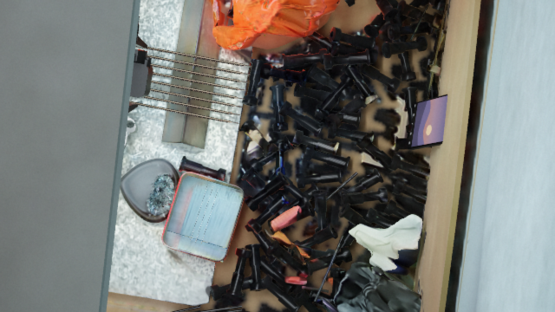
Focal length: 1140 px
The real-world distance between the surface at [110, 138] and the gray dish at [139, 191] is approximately 3.2 ft.
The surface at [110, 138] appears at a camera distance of 2.7 ft.
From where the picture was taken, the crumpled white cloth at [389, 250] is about 5.7 ft away.
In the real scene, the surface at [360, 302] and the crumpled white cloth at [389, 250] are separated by 0.3 ft, point to point.
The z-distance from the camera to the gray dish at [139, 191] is 5.9 ft.
